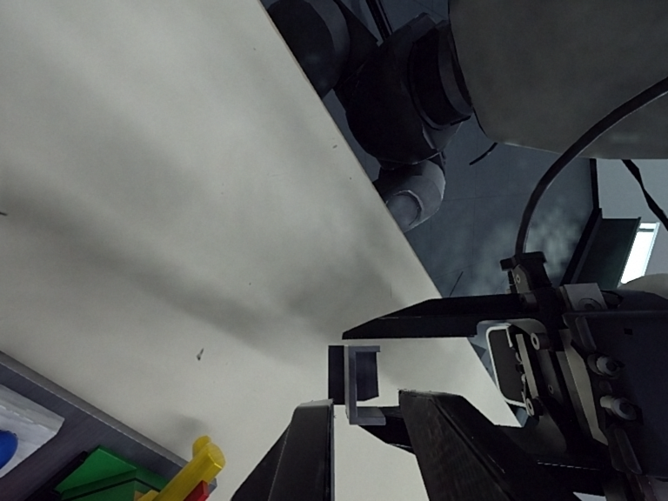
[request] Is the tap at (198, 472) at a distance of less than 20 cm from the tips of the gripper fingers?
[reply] yes
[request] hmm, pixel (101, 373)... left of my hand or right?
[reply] left
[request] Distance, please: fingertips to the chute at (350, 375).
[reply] 1.3 cm
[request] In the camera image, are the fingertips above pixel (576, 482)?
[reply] yes
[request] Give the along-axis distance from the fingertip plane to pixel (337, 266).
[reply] 10.6 cm
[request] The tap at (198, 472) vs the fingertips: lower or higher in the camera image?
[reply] lower
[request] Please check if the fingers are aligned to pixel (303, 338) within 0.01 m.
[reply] no
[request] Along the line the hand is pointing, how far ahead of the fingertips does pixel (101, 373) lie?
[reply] 4.3 cm
